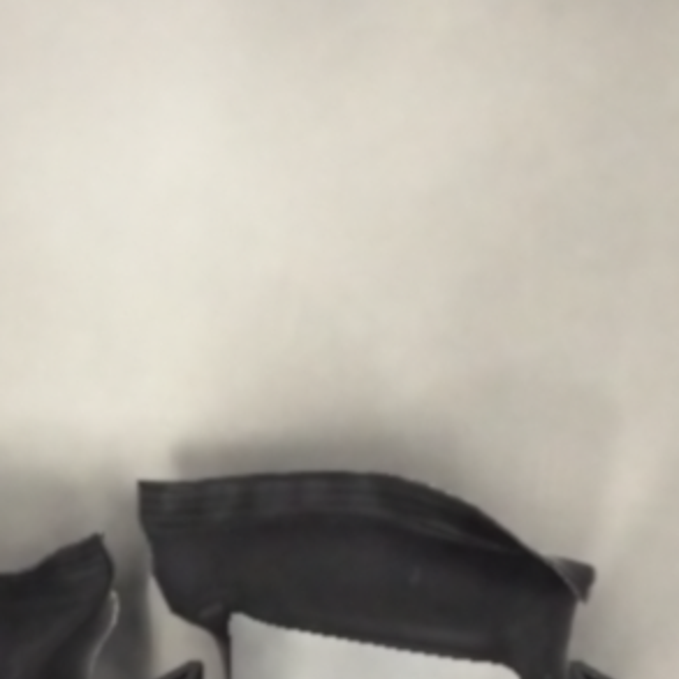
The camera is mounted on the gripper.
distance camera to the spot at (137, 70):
16 cm
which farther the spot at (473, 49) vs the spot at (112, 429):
the spot at (112, 429)
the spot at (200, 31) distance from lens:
15 cm
